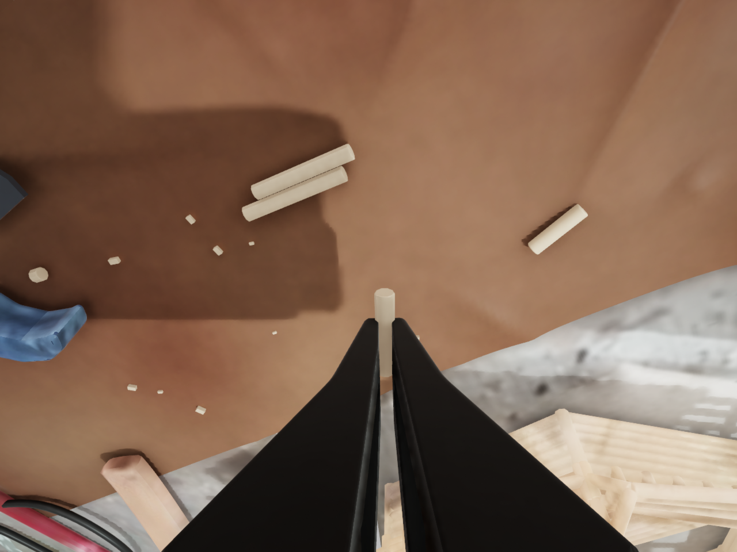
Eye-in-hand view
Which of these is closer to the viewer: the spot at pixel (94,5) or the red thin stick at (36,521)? That's the spot at pixel (94,5).
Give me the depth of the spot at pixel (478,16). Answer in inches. Approximately 4.1 in.
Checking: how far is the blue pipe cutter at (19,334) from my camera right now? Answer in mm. Somewhere near 150 mm.
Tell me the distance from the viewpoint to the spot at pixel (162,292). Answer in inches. Roughly 6.3 in.
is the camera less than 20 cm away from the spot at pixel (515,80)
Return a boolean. true
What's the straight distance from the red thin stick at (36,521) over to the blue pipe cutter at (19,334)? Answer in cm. Around 16.2 cm.
